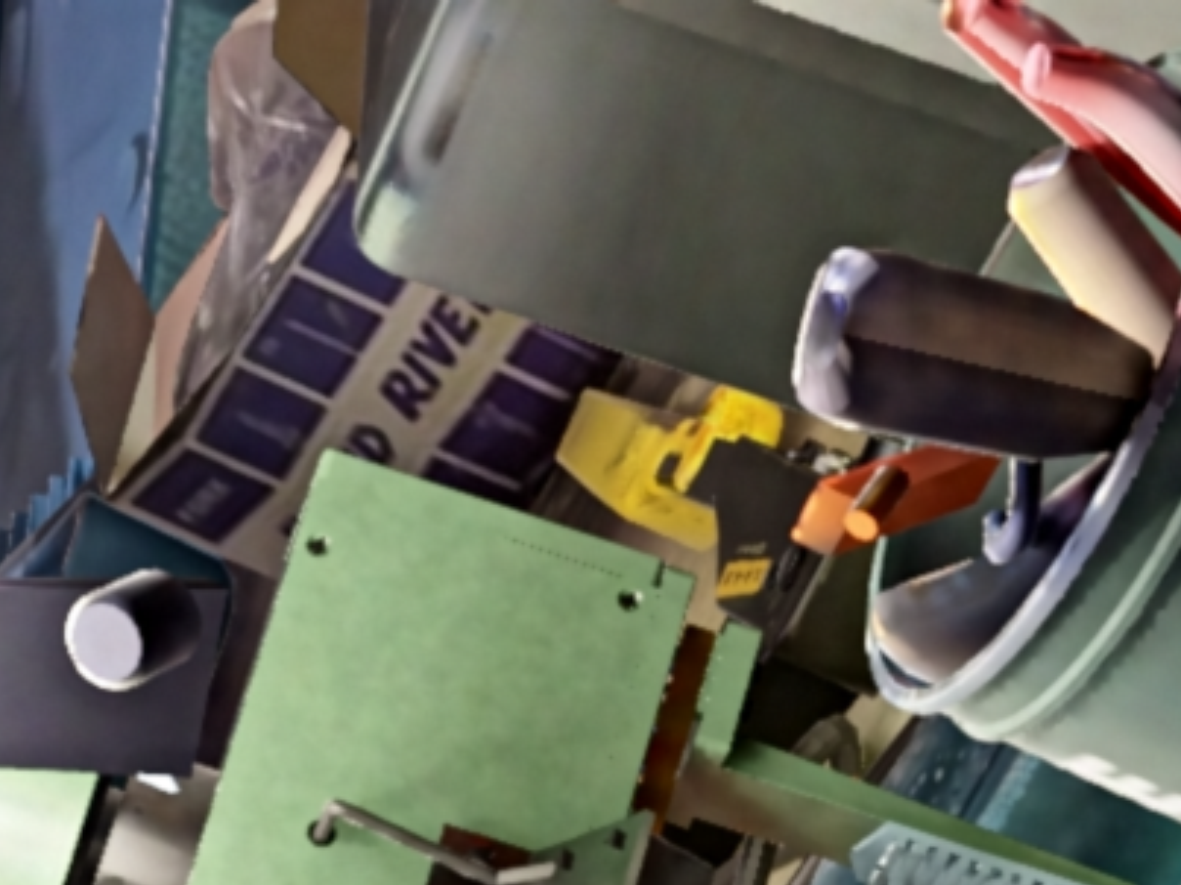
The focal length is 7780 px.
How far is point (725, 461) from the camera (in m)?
1.910
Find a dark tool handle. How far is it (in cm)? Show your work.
Position in the image: (1062, 382)
Edge pixels: (954, 448), (996, 278)
Apparent size = sqrt((996 - 954)**2 + (448 - 278)**2) = 175 px
Real size ~ 2.7 cm
Distance = focal length * real size / apparent size = 7780 * 2.7 / 175 = 120.0 cm
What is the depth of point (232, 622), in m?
2.458
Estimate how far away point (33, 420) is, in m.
2.682
